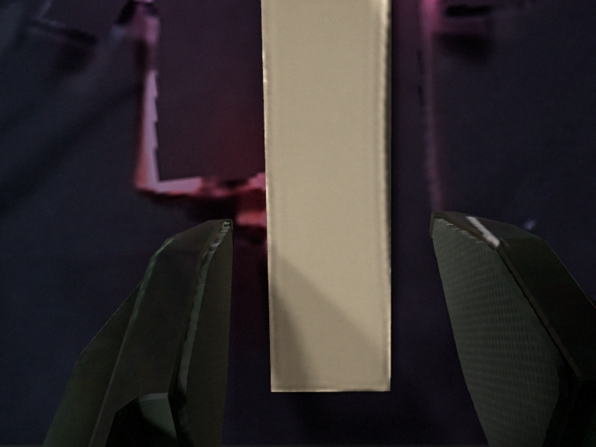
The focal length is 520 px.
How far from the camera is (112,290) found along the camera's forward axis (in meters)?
0.119

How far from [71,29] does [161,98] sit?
0.025m

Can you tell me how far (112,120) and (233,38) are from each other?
0.108 ft

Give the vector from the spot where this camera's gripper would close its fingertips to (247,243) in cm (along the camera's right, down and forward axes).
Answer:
(-1.9, 0.3, 1.2)

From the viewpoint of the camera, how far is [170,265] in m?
0.072

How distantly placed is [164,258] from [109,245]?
5.1 cm

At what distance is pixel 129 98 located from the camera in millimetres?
118

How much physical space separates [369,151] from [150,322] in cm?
6.8

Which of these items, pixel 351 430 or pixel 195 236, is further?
pixel 351 430

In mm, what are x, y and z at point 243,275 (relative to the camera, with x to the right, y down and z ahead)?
(-12, 12, 119)

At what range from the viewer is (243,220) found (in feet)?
0.390

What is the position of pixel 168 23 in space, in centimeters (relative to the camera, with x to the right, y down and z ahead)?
(-2.9, -4.5, 11.7)

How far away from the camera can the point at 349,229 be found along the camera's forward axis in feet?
0.380

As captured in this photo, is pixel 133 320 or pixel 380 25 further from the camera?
pixel 380 25

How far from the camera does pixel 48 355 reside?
120 mm

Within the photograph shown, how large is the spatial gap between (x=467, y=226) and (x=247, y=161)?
0.053 metres

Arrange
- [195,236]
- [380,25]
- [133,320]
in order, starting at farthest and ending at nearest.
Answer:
[380,25], [195,236], [133,320]

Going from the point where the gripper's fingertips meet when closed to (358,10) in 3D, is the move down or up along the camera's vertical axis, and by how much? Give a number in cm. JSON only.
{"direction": "up", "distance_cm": 4.8}

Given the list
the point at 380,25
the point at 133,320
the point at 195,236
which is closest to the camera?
the point at 133,320

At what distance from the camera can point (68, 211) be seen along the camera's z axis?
11.8 cm

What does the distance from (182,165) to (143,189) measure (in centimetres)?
1.0

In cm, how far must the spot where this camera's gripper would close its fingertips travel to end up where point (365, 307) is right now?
2.1

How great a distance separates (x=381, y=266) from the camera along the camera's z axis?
0.116 metres

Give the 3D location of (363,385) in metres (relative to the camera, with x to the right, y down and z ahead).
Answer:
(0.015, 0.036, 0.117)

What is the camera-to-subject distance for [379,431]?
4.78 inches

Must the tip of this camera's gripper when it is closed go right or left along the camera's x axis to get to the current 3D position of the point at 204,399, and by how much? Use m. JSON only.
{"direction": "left", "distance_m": 0.020}
